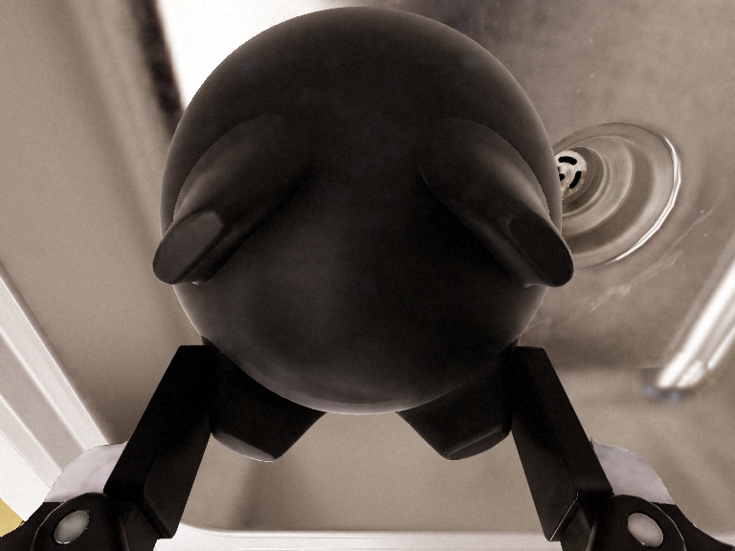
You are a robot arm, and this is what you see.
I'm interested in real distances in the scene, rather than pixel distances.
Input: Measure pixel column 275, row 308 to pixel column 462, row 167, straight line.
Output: Looks like 46mm.
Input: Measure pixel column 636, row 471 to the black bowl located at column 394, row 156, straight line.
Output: Looks like 76mm.
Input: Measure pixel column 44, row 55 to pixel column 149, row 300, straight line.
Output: Looks like 131mm.
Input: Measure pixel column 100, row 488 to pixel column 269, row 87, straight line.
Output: Looks like 84mm.
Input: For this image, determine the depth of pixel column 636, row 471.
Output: Estimated at 77mm.
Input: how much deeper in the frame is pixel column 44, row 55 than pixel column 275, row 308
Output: I'd say 82mm.
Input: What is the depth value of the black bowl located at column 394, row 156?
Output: 74mm or so.
